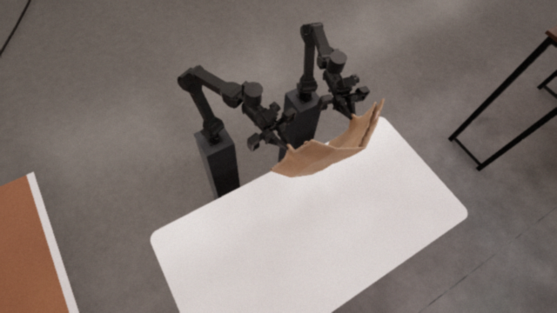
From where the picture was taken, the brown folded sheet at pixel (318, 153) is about 93 cm away.
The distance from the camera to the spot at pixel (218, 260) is 125 cm.
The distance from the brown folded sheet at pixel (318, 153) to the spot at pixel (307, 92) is 70 cm.
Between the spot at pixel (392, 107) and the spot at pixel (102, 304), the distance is 243 cm.
